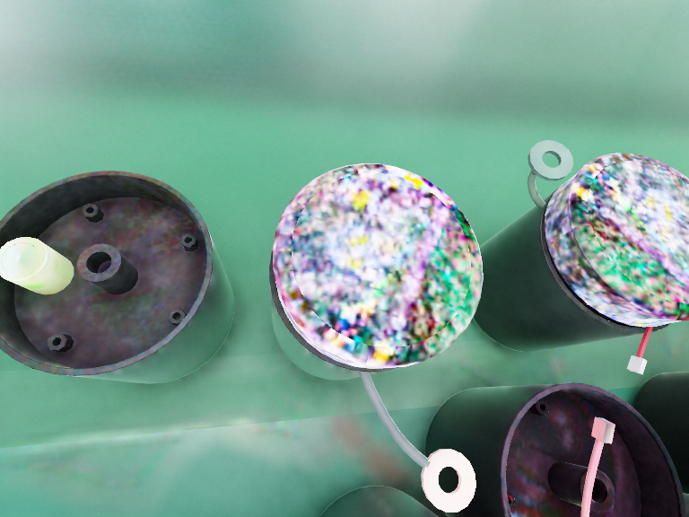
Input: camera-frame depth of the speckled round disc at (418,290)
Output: 12.7 centimetres from the camera.
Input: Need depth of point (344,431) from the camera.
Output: It's about 20.8 centimetres away.
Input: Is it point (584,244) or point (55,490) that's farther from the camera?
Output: That would be point (55,490).
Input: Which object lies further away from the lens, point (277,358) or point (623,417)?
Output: It's point (277,358).
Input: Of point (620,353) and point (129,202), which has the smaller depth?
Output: point (129,202)
